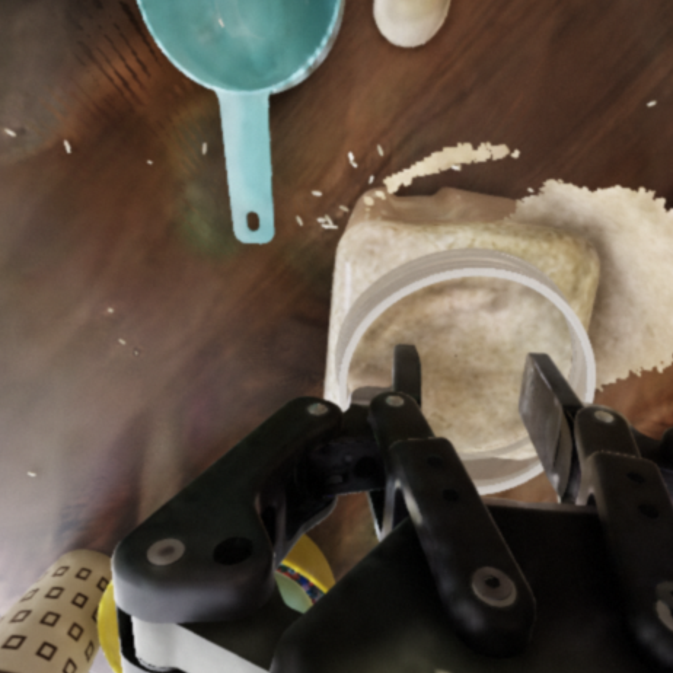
How far off are the gripper fingertips from the teal measuring cup @ <243, 2>?
Answer:
23 centimeters
What is the projected distance from the fingertips to the pale grains @ <656, 277> along the approach direction?
Answer:
2 centimeters
do i go right to grab the spoon @ <399, 18>? (Y/N)
Answer:
N
State the lateral offset of the pale grains @ <656, 277> with respect to the gripper tips.
Answer:
7 centimeters right
